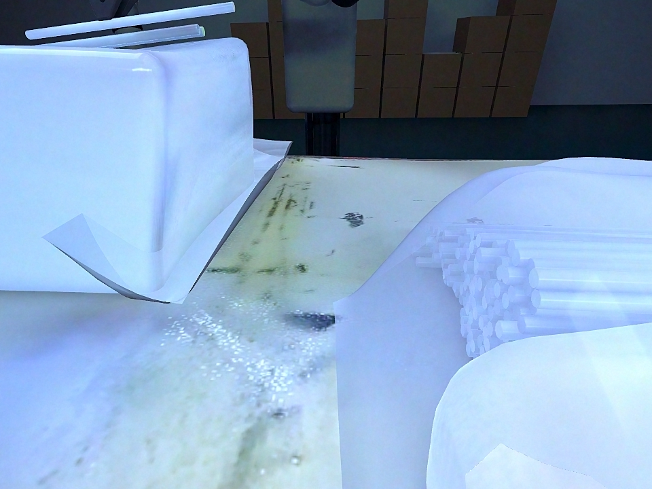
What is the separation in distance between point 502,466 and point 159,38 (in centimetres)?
36.7

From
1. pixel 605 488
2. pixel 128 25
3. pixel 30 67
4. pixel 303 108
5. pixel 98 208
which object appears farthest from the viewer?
pixel 303 108

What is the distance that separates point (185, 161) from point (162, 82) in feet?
0.199

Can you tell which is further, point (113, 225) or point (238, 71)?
point (238, 71)

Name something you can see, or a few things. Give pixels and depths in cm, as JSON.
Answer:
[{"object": "glue stick", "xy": [221, 7], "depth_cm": 31.9}, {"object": "white rectangular block", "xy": [159, 157], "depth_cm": 20.9}]

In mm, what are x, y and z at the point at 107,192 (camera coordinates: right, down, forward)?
(-132, -31, 213)

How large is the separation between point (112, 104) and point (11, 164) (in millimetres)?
77

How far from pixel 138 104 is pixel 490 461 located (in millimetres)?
216

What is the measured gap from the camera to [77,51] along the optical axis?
0.186 metres

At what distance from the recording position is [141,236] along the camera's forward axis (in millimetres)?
225

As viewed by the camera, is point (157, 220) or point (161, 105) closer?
point (161, 105)

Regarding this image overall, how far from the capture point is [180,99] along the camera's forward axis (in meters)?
0.218

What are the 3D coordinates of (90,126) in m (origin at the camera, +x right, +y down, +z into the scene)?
(-0.132, -0.066, 0.197)

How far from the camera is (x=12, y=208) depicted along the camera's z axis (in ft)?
0.716

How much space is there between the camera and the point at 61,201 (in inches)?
8.50

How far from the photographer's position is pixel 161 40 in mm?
322

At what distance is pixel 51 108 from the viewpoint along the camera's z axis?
193 mm

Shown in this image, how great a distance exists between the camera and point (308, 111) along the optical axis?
3.012 feet
